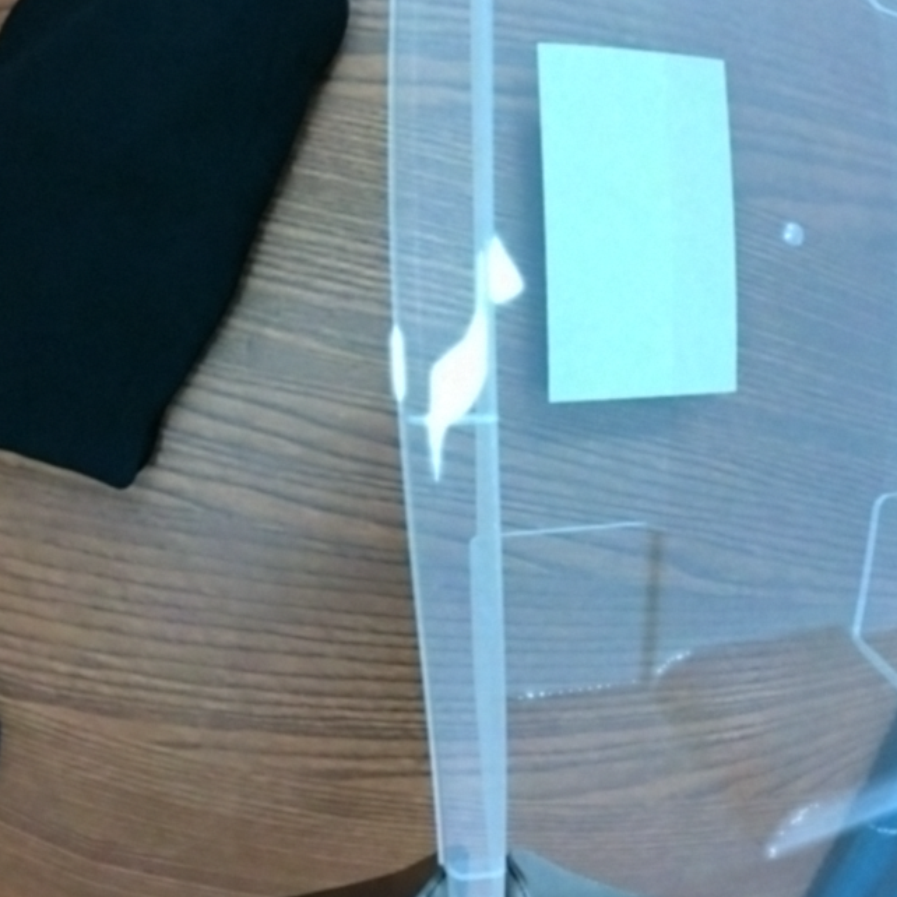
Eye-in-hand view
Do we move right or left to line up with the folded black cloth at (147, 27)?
Left.
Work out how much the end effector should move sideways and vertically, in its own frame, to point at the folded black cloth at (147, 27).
11.3 cm to the left, then 23.2 cm up.
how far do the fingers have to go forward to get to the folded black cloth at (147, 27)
1.9 cm.
